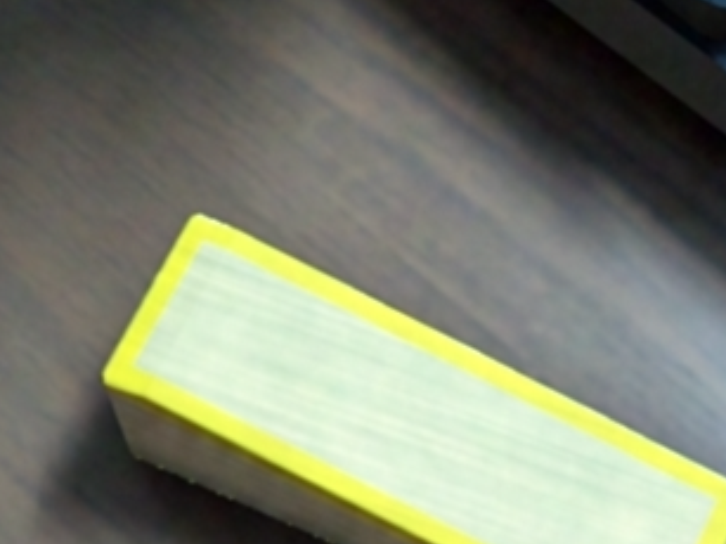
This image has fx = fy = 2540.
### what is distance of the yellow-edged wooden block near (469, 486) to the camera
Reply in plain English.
Close to 39 cm.

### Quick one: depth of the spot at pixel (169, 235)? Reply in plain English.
The camera is 43 cm from the spot at pixel (169, 235).

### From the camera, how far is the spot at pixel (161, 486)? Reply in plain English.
The depth is 41 cm.

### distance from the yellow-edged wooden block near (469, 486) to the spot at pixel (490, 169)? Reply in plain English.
The distance is about 7 cm.

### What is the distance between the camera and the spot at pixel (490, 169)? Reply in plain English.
Somewhere near 43 cm.

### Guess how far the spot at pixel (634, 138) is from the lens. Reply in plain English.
It's about 44 cm away.

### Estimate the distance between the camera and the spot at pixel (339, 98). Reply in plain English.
Estimated at 44 cm.

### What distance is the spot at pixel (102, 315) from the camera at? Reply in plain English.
Approximately 43 cm.

